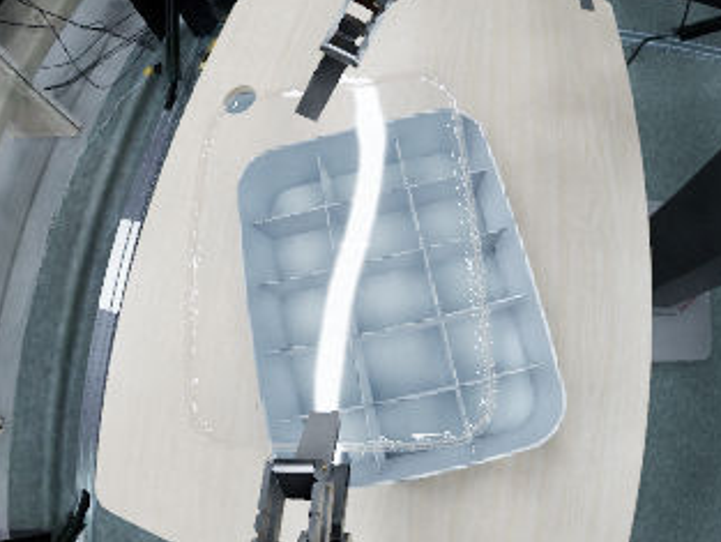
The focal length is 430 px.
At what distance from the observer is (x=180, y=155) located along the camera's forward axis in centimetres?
51.6

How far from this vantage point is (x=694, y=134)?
986mm

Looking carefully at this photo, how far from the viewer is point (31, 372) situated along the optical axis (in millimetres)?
1166

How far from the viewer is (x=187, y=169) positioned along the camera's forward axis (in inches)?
20.01

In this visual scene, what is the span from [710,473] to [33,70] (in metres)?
2.44

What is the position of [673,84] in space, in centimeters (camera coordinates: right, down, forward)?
(101.6, -57.9, 103.6)

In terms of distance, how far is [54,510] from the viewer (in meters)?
1.03

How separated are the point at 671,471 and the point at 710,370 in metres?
0.28

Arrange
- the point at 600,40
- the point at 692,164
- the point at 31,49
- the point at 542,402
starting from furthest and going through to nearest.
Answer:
the point at 31,49, the point at 692,164, the point at 600,40, the point at 542,402

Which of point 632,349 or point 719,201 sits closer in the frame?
point 632,349

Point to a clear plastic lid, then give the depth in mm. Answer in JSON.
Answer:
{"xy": [360, 266], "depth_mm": 317}

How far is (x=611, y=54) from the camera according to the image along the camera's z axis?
451mm

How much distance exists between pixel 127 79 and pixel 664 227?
180.7 centimetres

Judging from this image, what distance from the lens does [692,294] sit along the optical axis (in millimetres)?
711

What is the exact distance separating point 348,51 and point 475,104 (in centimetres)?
24.0

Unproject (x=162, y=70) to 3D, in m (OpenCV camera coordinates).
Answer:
(-0.770, -0.725, 1.388)

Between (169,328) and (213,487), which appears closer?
(213,487)

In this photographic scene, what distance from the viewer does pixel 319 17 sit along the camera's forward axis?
1.778 feet
